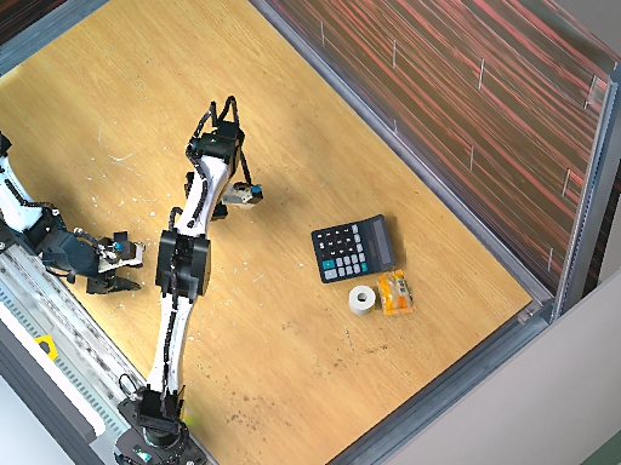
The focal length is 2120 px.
What's the depth of the snack packet at (392, 297) in this frame, in m? Number only. 4.19
How far away does the black calculator at (365, 241) sit from the point where this was shot, in m? Number only. 4.24
Checking: how far is the white tape roll at (369, 292) from my camera right now, in m? Number only. 4.18
Camera distance of point (364, 29), in m? Number only. 4.12
How far back from the lens is point (83, 44), in m? Number only. 4.46
Roughly how far is the black calculator at (365, 241) from the white tape roll at (369, 292) in the actual scene, in m? Number only. 0.12
So is point (391, 397) further from the camera than 2 m, would you say? (yes/no) yes
What's the spatial distance between the snack packet at (392, 297) and point (106, 304), in m? Number only. 0.57
